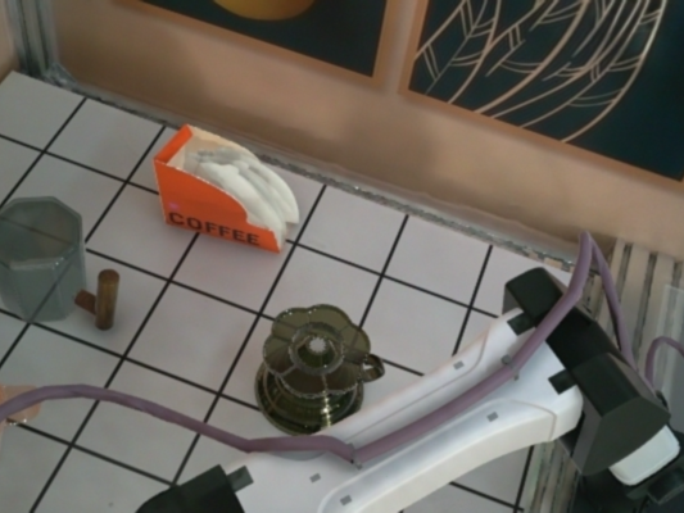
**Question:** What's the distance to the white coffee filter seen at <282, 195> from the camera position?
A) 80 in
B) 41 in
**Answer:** B

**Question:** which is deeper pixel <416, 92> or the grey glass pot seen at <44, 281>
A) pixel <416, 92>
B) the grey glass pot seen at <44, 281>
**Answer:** A

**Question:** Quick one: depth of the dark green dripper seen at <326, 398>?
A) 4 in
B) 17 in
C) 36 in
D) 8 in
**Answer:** C

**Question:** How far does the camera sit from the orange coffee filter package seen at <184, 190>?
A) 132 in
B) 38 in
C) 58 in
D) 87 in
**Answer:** B

